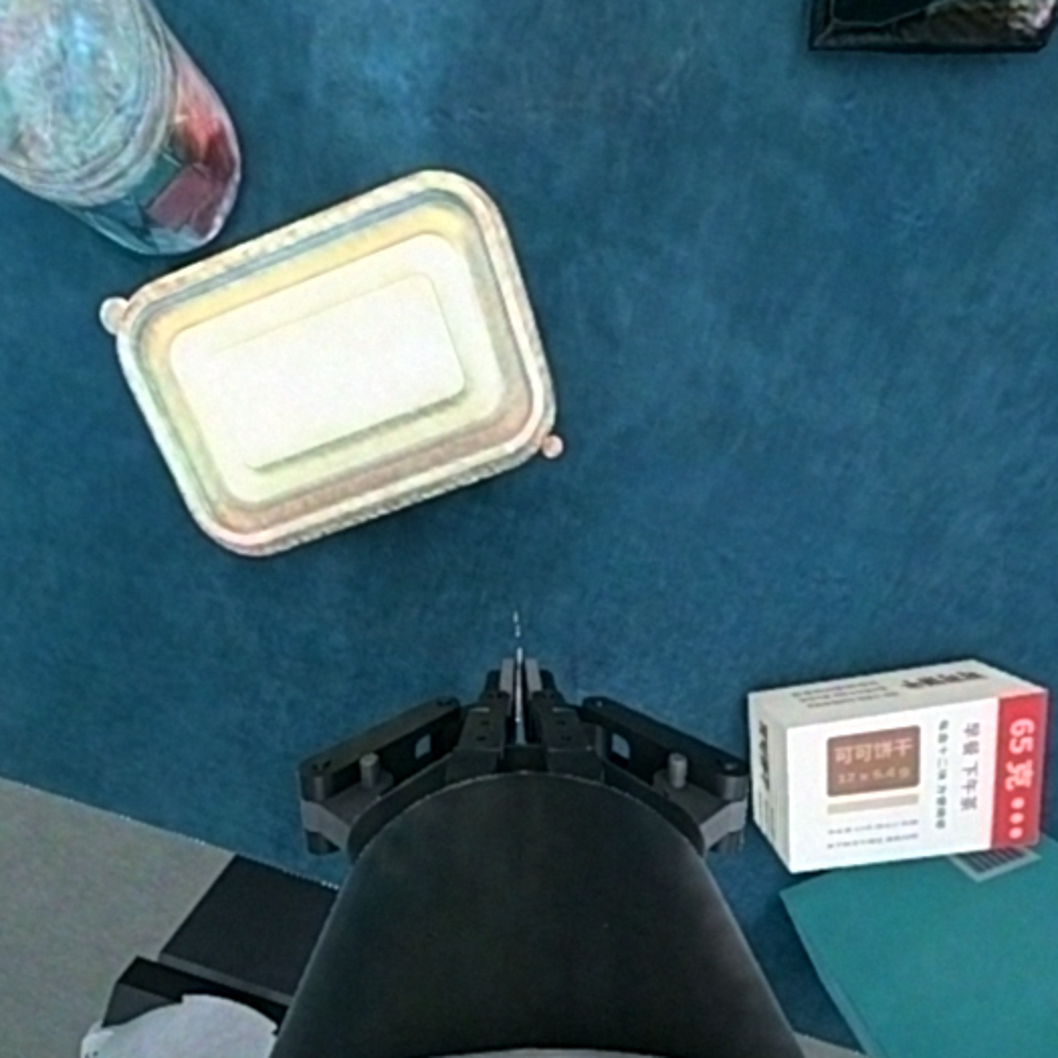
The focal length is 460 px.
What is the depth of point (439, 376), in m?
0.21
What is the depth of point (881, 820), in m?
0.28
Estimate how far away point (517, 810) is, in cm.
7.2
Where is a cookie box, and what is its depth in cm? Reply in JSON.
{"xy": [911, 746], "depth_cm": 26.8}
